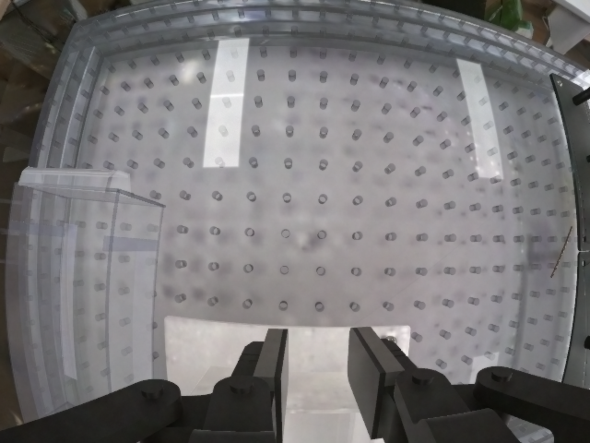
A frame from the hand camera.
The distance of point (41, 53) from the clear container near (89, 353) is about 1.170 m.
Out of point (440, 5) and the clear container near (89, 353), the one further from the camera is point (440, 5).
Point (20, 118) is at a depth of 1.015 m.
